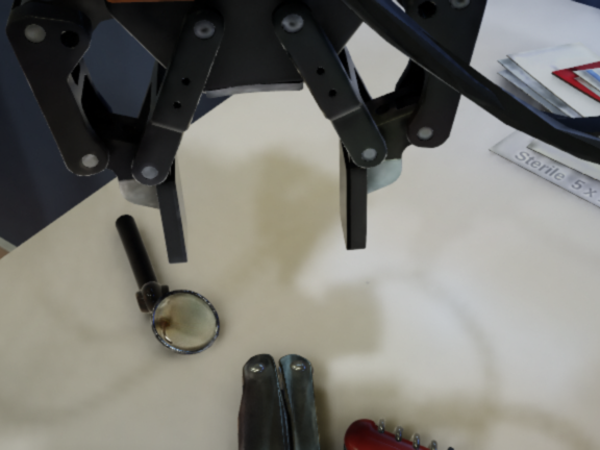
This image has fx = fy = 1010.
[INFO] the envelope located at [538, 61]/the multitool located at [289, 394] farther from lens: The envelope.
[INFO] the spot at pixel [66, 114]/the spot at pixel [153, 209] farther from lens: The spot at pixel [153, 209].
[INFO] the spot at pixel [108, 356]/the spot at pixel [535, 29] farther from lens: The spot at pixel [535, 29].
